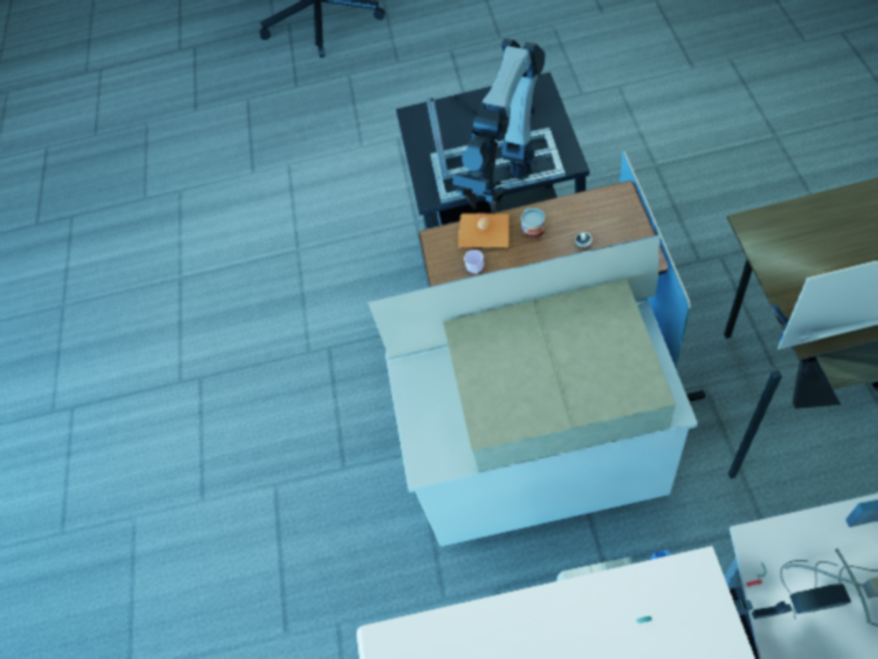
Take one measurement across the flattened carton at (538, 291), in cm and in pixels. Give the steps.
True size: about 75.3 cm
Edge pixels: (378, 329), (658, 264)
Size in pixels = sqrt((658 - 378)^2 + (329 - 264)^2) = 287 px
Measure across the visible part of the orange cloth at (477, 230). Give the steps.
True size: about 14.6 cm
Edge pixels: (458, 230), (508, 230)
Size in pixels = 508 - 458 = 50 px
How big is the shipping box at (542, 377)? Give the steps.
True size: about 49.9 cm
Edge pixels: (459, 397), (655, 351)
Size in pixels = sqrt((655 - 459)^2 + (397 - 351)^2) = 201 px
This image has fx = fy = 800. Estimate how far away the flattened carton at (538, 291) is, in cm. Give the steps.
Depth = focal length * true size / size in pixels = 800 * 75.3 / 287 = 209.9 cm
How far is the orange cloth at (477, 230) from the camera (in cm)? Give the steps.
Depth = focal length * true size / size in pixels = 800 * 14.6 / 50 = 233.6 cm
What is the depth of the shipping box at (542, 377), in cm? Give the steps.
Depth = focal length * true size / size in pixels = 800 * 49.9 / 201 = 198.6 cm
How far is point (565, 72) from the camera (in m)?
3.604
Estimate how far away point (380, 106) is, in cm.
365.7
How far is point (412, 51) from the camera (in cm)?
383.1
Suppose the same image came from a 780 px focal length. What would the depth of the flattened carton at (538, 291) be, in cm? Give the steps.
Depth = focal length * true size / size in pixels = 780 * 75.3 / 287 = 204.6 cm
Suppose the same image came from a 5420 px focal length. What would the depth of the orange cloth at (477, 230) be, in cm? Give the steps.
Depth = focal length * true size / size in pixels = 5420 * 14.6 / 50 = 1582.6 cm
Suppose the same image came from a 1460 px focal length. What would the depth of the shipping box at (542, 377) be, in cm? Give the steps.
Depth = focal length * true size / size in pixels = 1460 * 49.9 / 201 = 362.5 cm
